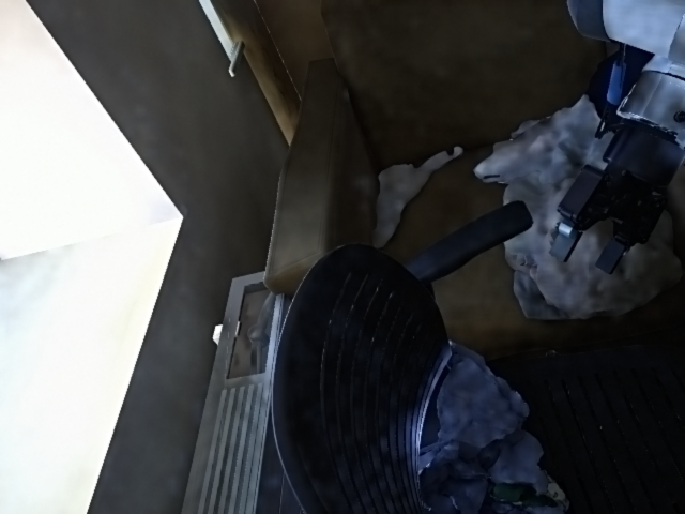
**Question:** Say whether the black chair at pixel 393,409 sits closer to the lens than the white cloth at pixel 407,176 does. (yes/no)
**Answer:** yes

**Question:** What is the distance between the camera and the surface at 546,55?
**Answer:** 51.8 inches

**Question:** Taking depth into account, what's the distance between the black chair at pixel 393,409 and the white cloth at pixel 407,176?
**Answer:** 29.9 inches

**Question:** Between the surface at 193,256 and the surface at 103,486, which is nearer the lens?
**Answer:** the surface at 103,486

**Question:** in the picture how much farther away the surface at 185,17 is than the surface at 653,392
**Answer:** 15.3 inches

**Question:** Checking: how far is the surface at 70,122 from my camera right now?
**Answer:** 38.0 inches

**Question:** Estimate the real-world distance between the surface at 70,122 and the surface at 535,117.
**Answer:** 38.4 inches

